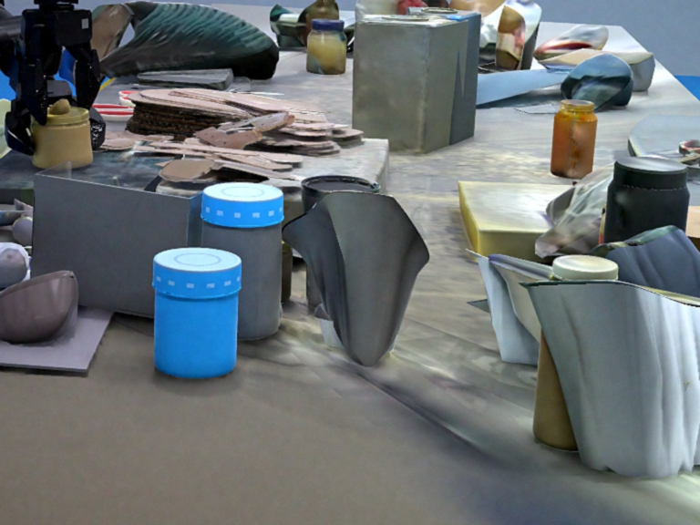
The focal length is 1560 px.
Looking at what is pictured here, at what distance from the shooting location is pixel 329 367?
5.234 feet

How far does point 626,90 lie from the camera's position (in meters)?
3.211

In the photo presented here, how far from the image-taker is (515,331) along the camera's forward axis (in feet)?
5.334

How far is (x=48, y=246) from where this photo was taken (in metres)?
1.719

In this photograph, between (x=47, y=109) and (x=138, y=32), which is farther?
(x=138, y=32)

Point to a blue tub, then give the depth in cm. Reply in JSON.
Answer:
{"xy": [199, 334], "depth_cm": 152.6}

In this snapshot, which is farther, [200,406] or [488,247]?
[488,247]

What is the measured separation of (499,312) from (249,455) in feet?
1.231

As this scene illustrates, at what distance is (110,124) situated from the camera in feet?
9.047

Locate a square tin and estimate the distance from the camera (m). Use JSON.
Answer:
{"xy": [383, 99], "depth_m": 2.651}

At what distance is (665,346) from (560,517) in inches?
7.45

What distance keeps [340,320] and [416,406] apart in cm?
16.3

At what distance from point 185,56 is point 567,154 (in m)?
0.985

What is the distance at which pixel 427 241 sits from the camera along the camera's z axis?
2106 mm

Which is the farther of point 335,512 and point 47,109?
point 47,109

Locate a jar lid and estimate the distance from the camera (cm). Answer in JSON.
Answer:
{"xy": [56, 111], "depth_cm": 224.0}

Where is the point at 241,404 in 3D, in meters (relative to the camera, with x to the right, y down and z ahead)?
(-0.103, 0.135, 1.483)

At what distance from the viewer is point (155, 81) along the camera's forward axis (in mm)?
3121

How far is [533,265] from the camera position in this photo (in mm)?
1589

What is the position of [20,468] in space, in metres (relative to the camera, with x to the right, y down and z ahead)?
(-0.278, 0.173, 1.313)
